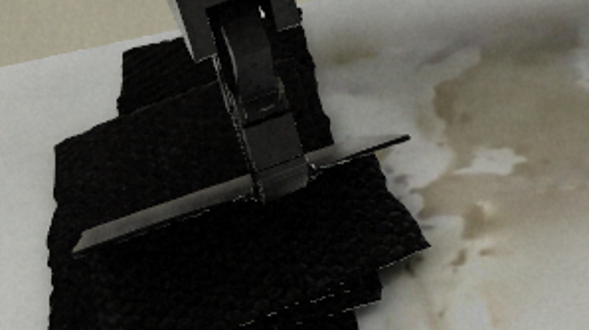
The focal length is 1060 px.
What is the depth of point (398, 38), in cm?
83.8
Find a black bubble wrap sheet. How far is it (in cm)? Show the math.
Location: (356, 224)
Endpoints: (97, 305), (395, 199)
Size in the image = √((395 - 97)² + (305 - 199)²) = 316 px
Real size ≈ 20.6 cm
Distance = focal length · real size / size in the image = 1060 · 20.6 / 316 = 69.1 cm
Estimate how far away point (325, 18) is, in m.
0.889
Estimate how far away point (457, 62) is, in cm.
79.3
